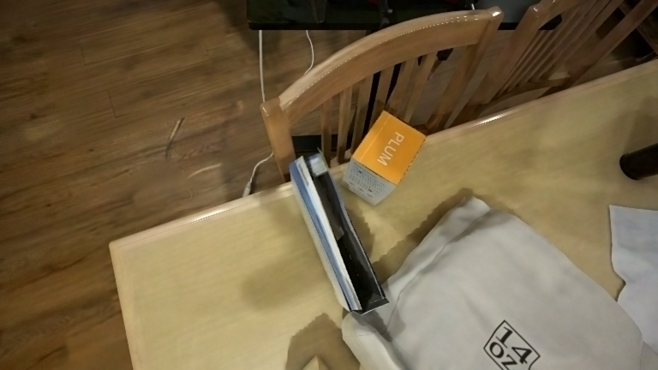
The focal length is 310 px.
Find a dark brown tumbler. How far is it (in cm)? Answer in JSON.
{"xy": [639, 167], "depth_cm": 55.3}
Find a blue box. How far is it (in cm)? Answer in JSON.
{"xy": [348, 289], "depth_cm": 34.0}
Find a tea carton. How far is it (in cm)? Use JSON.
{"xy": [402, 139], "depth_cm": 41.3}
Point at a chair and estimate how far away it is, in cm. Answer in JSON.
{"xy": [523, 44], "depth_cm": 59.5}
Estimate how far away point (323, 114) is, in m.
0.554
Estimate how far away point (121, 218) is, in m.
1.204
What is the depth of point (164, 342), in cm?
44.2
